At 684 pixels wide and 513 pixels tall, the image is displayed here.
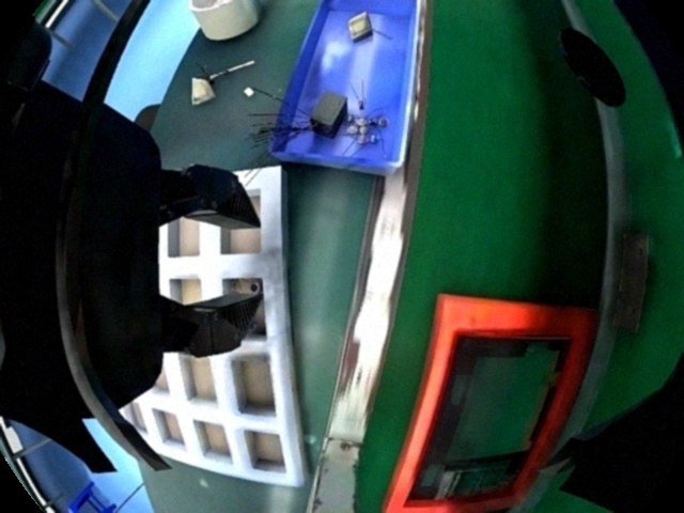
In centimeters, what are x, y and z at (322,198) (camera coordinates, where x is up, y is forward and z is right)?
(5.6, 25.6, -1.9)

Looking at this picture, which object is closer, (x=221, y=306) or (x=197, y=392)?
(x=221, y=306)

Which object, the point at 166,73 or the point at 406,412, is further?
the point at 166,73

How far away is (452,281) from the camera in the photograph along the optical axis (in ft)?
0.837

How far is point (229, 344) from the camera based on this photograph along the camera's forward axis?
14.5cm

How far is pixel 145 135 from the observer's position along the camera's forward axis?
2.43 inches

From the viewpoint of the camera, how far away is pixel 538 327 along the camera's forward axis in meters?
0.221

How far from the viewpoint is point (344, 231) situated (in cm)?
25.5

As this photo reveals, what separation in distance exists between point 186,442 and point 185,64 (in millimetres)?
505

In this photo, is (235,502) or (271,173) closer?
(271,173)

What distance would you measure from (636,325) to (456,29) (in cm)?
46.0

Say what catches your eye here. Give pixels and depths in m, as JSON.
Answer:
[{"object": "red holder", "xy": [425, 408], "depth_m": 0.228}]

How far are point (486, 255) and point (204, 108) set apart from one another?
365 millimetres

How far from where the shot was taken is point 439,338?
0.228 metres

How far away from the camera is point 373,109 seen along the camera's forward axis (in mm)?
251

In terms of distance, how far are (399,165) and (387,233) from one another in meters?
0.070

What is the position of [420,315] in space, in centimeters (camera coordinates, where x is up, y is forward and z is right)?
(-5.9, 25.7, 7.8)

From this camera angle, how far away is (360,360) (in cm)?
25.3
